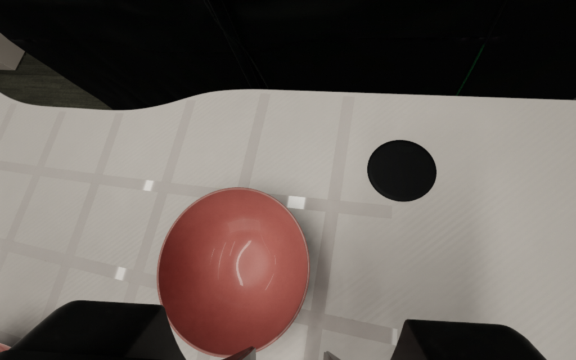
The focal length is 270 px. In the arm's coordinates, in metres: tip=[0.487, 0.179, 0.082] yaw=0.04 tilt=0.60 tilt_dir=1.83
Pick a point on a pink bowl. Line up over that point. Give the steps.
Pink bowl: pixel (227, 251)
Spot straight below the gripper: (308, 320)
Offset right in the picture ≈ -0.076 m
Offset up in the picture ≈ 0.053 m
Picture right, in the arm's axes = (cos(yaw), sin(yaw)) = (cos(0.04), sin(0.04)) = (0.999, 0.040)
Picture up, in the arm's axes = (-sin(yaw), cos(yaw)) = (-0.040, 0.999)
Move = offset right × picture right + offset up × picture up = -0.076 × (0.999, 0.040) + 0.053 × (-0.040, 0.999) = (-0.078, 0.050) m
Goal = tip + move = (0.487, 0.179) + (-0.078, 0.050) = (0.409, 0.229) m
Distance to move = √((-0.078)² + 0.050²) = 0.093 m
Lined up before moving (within 0.02 m)? 0.093 ≥ 0.02, so no
